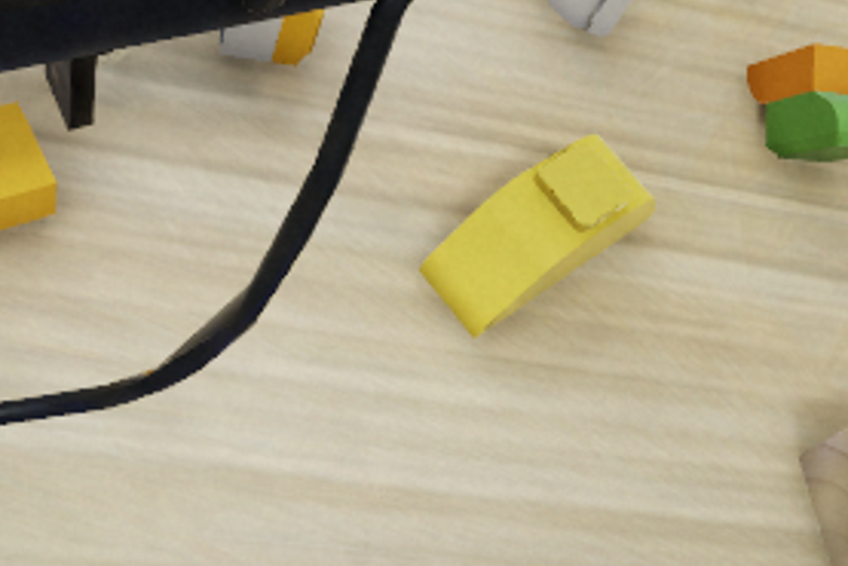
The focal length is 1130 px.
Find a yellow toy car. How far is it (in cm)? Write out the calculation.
Position in the image: (503, 230)
Endpoints: (439, 296), (627, 167)
Span in the image = √((627 - 439)² + (296 - 167)²) = 228 px
Physical span ≈ 8.2 cm
Distance = focal length × physical span / span in the image = 1130 × 8.2 / 228 = 40.6 cm
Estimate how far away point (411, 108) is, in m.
0.43
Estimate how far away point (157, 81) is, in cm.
40.4
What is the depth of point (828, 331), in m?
0.45
